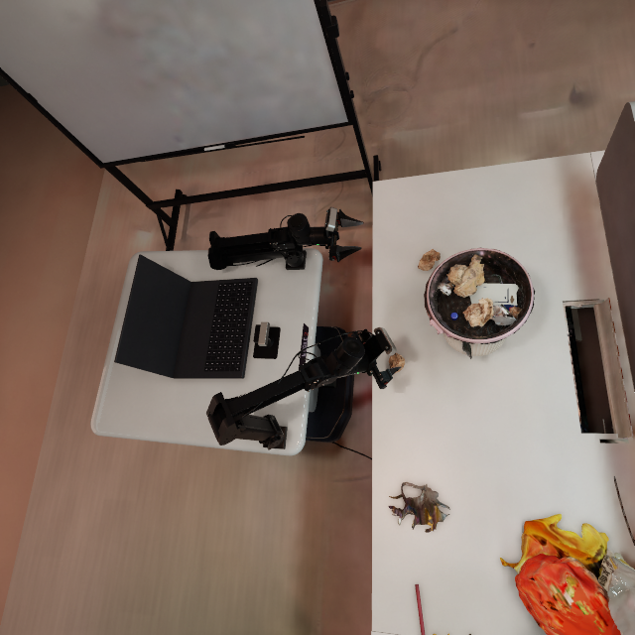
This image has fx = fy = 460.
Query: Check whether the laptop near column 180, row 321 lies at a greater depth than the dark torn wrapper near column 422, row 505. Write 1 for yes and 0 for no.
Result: 1
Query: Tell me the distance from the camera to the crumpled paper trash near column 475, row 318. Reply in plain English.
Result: Somewhere near 3.7 ft.
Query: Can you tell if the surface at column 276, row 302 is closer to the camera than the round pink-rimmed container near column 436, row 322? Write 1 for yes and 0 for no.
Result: 0
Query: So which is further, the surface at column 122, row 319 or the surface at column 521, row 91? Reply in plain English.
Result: The surface at column 521, row 91 lies farther out.
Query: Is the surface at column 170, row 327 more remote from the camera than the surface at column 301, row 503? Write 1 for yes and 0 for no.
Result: 0
